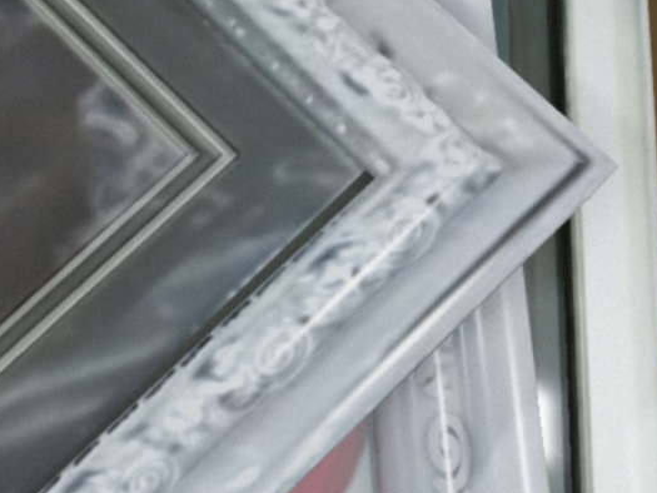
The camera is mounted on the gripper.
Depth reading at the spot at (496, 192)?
7.8 inches
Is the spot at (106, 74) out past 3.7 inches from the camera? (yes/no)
yes
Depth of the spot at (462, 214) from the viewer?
7.8 inches
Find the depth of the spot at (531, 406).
8.1 inches
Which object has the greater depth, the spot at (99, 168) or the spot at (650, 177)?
the spot at (650, 177)
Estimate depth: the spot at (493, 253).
7.5 inches
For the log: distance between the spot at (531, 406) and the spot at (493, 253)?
1.3 inches
